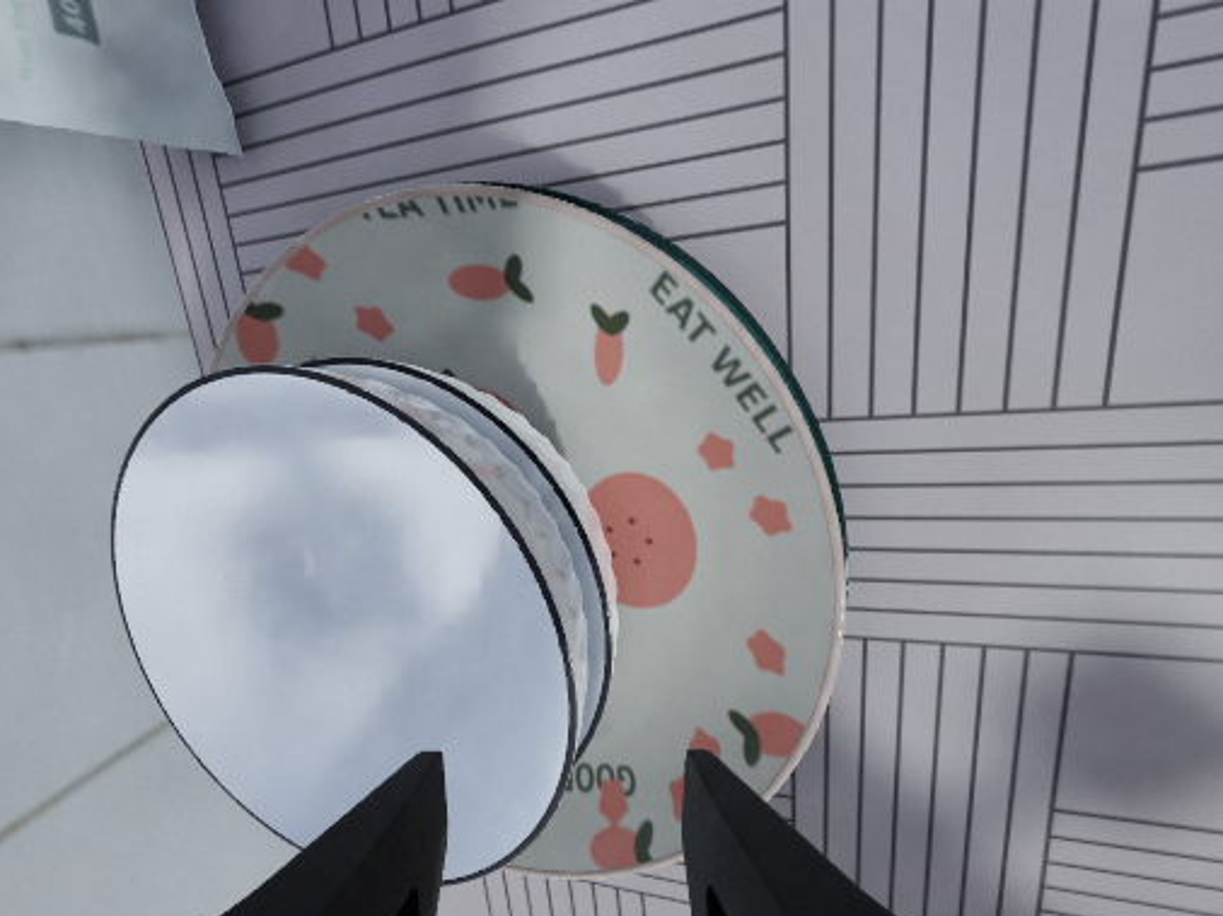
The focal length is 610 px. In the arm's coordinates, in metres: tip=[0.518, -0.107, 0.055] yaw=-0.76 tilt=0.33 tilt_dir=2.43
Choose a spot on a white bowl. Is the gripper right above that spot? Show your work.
White bowl: pixel (327, 561)
Where the gripper would land: (683, 528)
Offset right in the picture ≈ -0.095 m
Offset up in the picture ≈ -0.010 m
Picture right, in the arm's axes = (cos(yaw), sin(yaw)) = (cos(-0.76), sin(-0.76)) = (0.725, -0.689)
Picture up, in the arm's axes = (-sin(yaw), cos(yaw)) = (0.689, 0.725)
Move = offset right * picture right + offset up * picture up = -0.095 * (0.725, -0.689) + (-0.010) * (0.689, 0.725) = (-0.076, 0.058) m
New position = tip + move = (0.518, -0.107) + (-0.076, 0.058) = (0.442, -0.049) m
Length of the move = sqrt((-0.076)^2 + 0.058^2) = 0.096 m
Lined up (within 0.02 m)? 0.096 >= 0.02, so no
